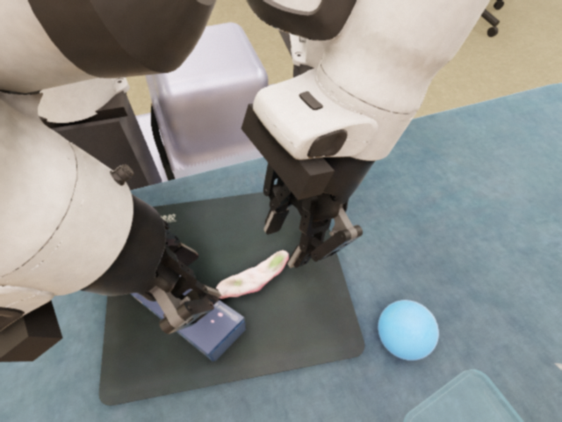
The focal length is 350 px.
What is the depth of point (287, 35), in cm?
73.6
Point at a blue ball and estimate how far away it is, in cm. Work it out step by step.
Pixel: (420, 338)
Edge pixels: (388, 350), (428, 310)
Span in the image = sqrt((428 - 388)^2 + (350 - 310)^2) = 57 px
Physical span: about 6.1 cm
Depth = focal length * physical span / span in the image = 350 * 6.1 / 57 = 37.5 cm
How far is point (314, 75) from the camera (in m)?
0.283
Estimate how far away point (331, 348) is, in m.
0.405
